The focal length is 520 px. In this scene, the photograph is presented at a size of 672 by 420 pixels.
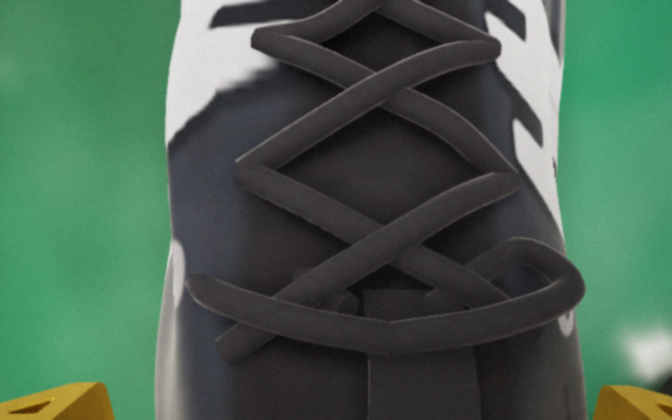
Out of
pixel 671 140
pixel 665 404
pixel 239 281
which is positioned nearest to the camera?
pixel 239 281

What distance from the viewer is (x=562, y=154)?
0.143 meters

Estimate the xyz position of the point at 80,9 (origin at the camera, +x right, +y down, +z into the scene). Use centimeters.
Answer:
(-6.6, -5.2, 13.5)

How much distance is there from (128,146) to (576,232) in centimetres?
12.9

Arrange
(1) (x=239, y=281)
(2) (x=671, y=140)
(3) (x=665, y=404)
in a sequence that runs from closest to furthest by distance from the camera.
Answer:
(1) (x=239, y=281) → (3) (x=665, y=404) → (2) (x=671, y=140)

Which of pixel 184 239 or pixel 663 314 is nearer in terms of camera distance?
pixel 184 239

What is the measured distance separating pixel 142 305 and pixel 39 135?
5.6 cm

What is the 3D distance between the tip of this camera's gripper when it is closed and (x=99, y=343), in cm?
10.0

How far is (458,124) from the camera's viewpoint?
2.38 inches

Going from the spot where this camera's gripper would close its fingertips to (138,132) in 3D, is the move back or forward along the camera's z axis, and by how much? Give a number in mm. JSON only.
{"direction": "forward", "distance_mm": 47}

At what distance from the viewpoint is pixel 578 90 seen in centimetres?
13.8

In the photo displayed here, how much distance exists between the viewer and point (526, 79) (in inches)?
3.03

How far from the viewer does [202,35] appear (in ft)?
0.234

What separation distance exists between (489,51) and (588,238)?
98 millimetres

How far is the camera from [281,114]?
0.065m

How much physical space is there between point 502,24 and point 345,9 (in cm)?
2.6

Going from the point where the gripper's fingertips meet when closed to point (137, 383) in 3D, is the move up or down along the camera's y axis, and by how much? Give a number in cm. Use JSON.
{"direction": "down", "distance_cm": 2.0}

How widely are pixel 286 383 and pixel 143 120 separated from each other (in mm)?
112

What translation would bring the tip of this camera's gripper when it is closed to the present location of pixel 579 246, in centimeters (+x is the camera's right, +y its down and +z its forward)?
(6.7, -2.5, 5.4)

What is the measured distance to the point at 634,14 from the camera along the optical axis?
0.133 metres

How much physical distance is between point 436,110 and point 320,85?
16 millimetres

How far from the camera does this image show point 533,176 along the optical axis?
0.071 m

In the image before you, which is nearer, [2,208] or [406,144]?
[406,144]

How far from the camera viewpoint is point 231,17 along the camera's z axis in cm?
7.3

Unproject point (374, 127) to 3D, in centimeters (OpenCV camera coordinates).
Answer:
(0.5, -1.0, 6.4)

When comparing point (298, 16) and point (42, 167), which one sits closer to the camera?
point (298, 16)

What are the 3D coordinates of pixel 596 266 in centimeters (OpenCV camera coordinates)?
(7.6, 1.6, 15.1)
